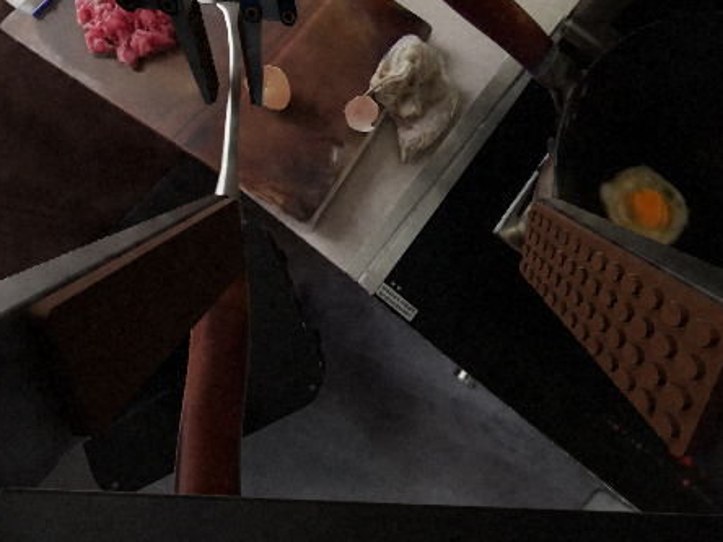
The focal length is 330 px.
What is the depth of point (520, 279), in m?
0.432
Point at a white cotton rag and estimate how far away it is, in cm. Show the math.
Pixel: (411, 75)
Opposite edges: (388, 50), (437, 136)
Apparent span = √((437 - 388)² + (136 - 50)²) = 99 px
True span ≈ 12.4 cm
Distance = focal length · true span / apparent span = 330 · 12.4 / 99 = 41.3 cm
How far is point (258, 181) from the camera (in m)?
0.394
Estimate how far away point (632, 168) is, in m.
0.375
